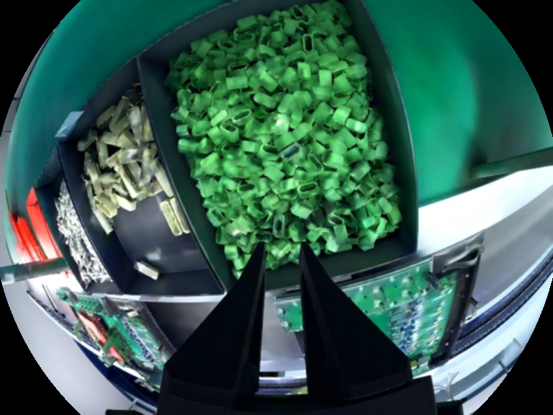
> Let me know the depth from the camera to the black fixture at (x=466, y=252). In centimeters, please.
The camera is 15.5 cm from the black fixture at (x=466, y=252).
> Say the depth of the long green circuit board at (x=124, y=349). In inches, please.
Around 11.7 in.
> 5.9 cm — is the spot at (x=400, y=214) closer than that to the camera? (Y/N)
N
